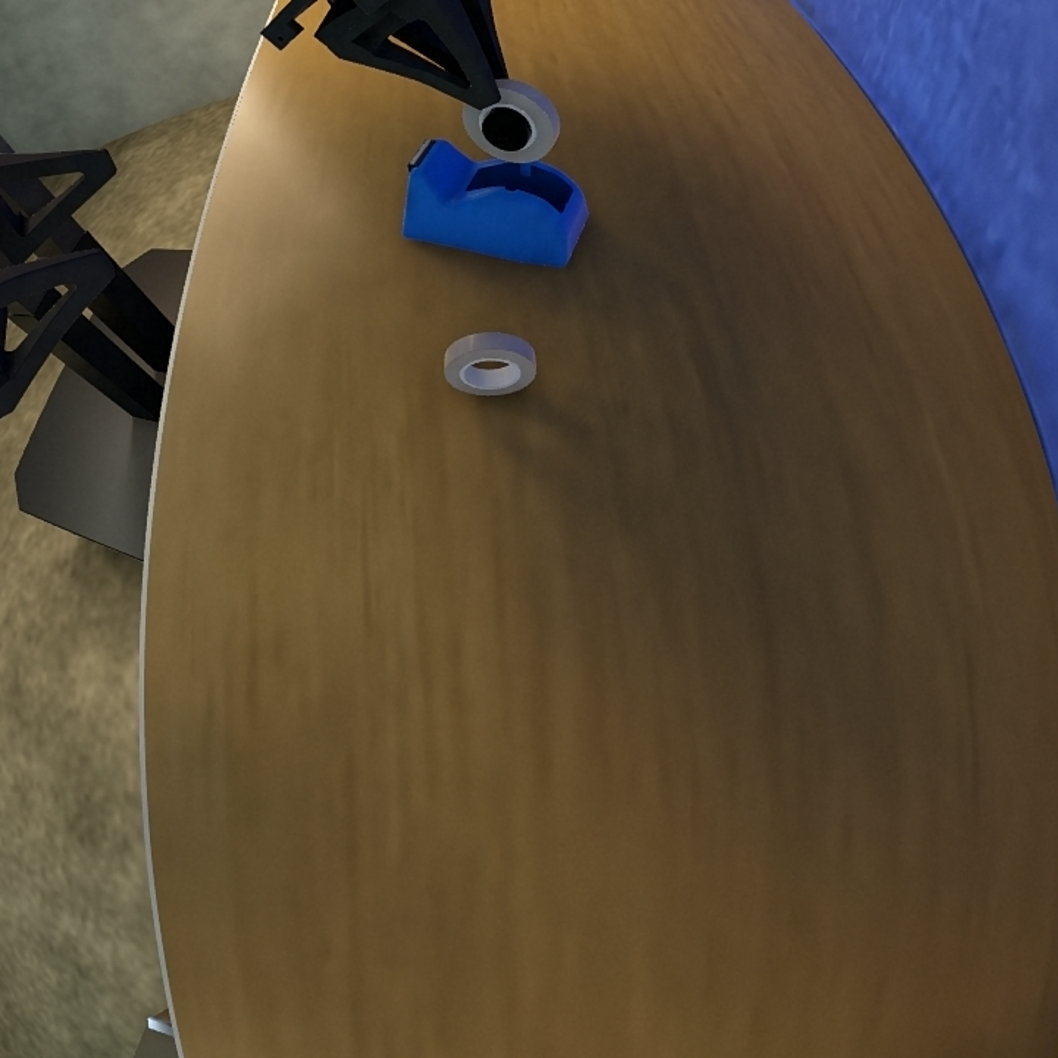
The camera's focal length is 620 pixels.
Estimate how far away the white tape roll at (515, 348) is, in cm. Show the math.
Physical size: about 4.3 cm
Opposite edges: (445, 363), (536, 363)
Size in the image = 536 - 445 = 91 px
Depth = focal length * physical size / size in the image = 620 * 4.3 / 91 = 29.3 cm
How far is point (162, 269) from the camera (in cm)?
105.1
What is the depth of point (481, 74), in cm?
21.9
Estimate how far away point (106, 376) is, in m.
0.790
